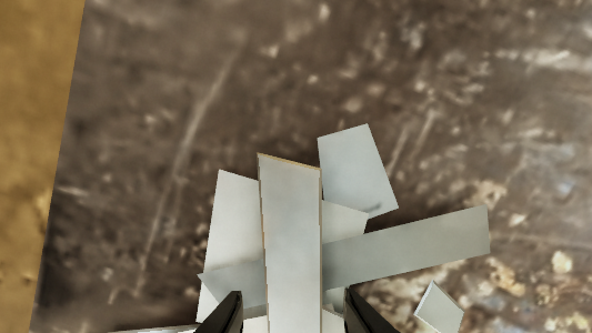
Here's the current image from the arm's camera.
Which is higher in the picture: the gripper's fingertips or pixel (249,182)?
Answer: Pixel (249,182) is higher in the picture.
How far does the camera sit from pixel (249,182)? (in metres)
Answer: Maybe 0.13 m.
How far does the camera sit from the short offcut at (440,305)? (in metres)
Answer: Maybe 0.14 m.
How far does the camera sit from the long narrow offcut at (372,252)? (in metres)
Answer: Maybe 0.13 m.
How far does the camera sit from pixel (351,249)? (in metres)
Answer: Maybe 0.13 m.
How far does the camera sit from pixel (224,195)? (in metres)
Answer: Maybe 0.13 m.
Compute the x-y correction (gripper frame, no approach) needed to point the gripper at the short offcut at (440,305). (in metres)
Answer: The alignment correction needed for the short offcut at (440,305) in the tool frame is 0.08 m to the right and 0.02 m down.
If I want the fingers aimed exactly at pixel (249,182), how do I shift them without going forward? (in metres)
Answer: The move is 0.02 m to the left and 0.05 m up.
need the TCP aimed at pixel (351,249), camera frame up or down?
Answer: It's up.
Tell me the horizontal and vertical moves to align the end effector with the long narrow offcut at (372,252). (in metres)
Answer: The move is 0.04 m to the right and 0.02 m up.
